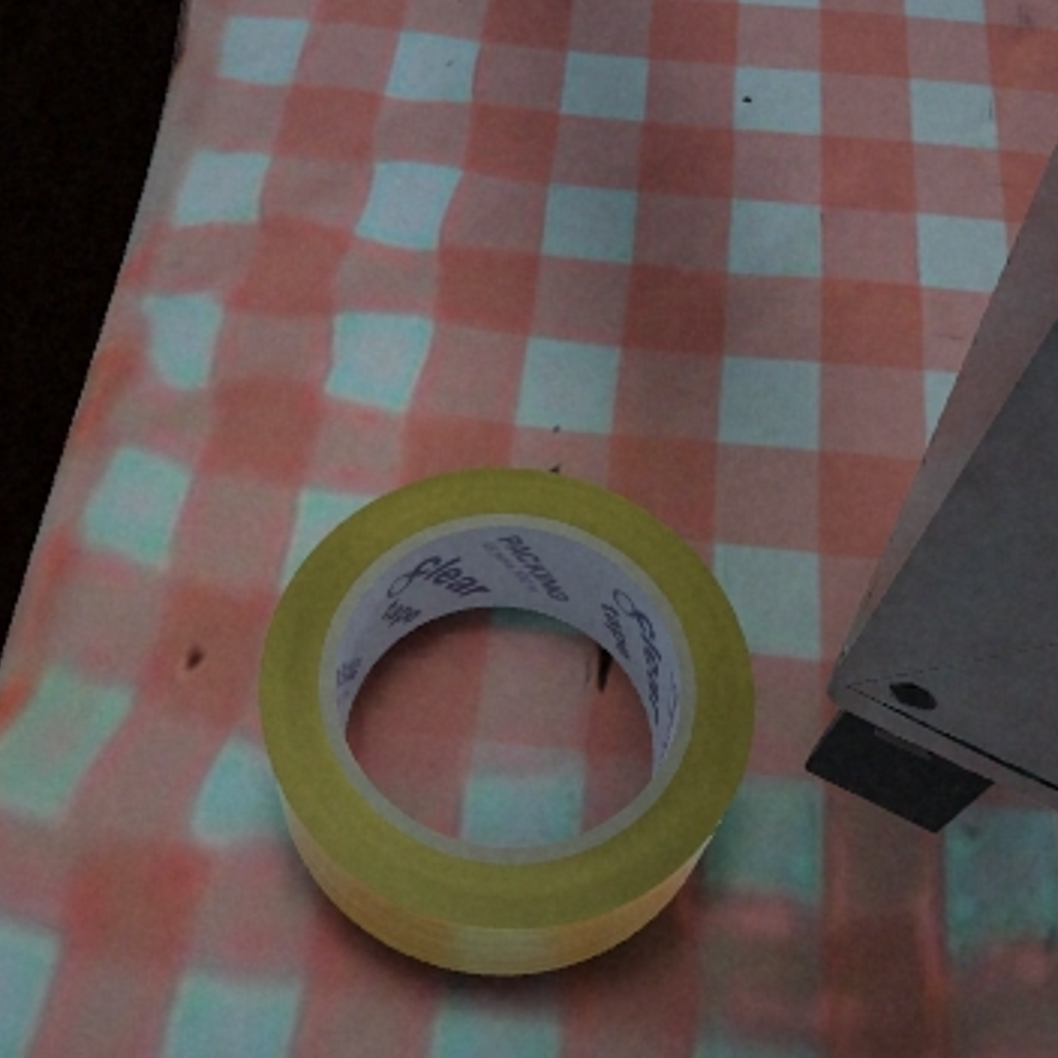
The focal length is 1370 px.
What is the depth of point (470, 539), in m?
0.33
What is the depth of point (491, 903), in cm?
27.7
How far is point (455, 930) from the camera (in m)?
0.28
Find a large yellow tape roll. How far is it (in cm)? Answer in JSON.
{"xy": [536, 906], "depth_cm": 27.7}
